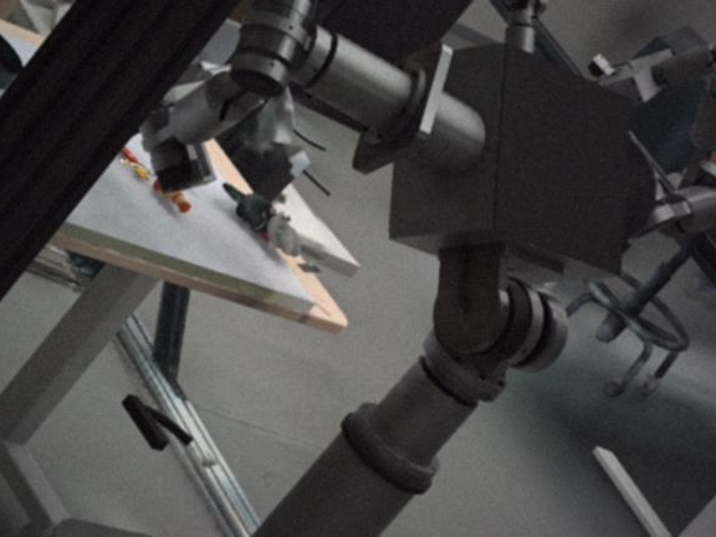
<question>How much distance separates the camera from the point at [126, 486]? Measure in m. Roughly is fine.</question>
<answer>5.2</answer>
<question>Looking at this photo, is the point at [303, 351] or the point at [515, 344] farther from where the picture was taken?</question>
<answer>point at [303, 351]</answer>
<question>The point at [78, 527] — depth? Measure in m. Roughly is fine.</question>
<answer>4.2</answer>
<question>How far is the point at [491, 259] from where the picture was taken? Measure in m. Roughly is fine.</question>
<answer>3.9</answer>
<question>how far is the point at [126, 486] from the point at [491, 259] in real life
Measure in m. Roughly is fine.</question>
<answer>1.5</answer>
<question>I need the actual distance from the point at [515, 344] to the point at [78, 527], not the on-screen one. Measure in m. Roughly is fine.</question>
<answer>0.7</answer>
<question>Under 10 m from the camera, the point at [192, 506]? Reply YES or NO.</question>
<answer>YES</answer>
<question>Determine whether the point at [235, 413] is positioned at a distance of less than 2 m from the camera. Reply YES or NO.</question>
<answer>NO</answer>
